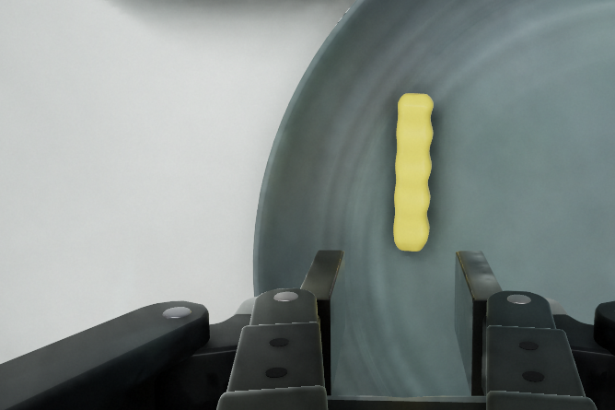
Q: So is the point at (327, 87) left of the fingers, or right of them?
A: left
Q: Which way and how far, horizontally and vertically, to line the fingers up with the point at (60, 63)? (Unit: m) Number only. Positive means right and down.
A: [-0.13, -0.06]
Q: In the eye-in-hand camera, how far vertically is the point at (327, 87) from the gripper's approach line? (Unit: m) Number only. Use signs: + is down.
A: -0.05
Q: In this picture, how far from the camera is the yellow potato chip near (410, 198)? (Unit: m) Number only.
A: 0.20
Q: Still short of the point at (327, 87) after the jaws advance 0.093 meters straight ahead?
A: nope
Q: Tell me if the tool tip is pointed at the yellow potato chip near (410, 198) with no more than 0.04 meters of miss.
A: yep
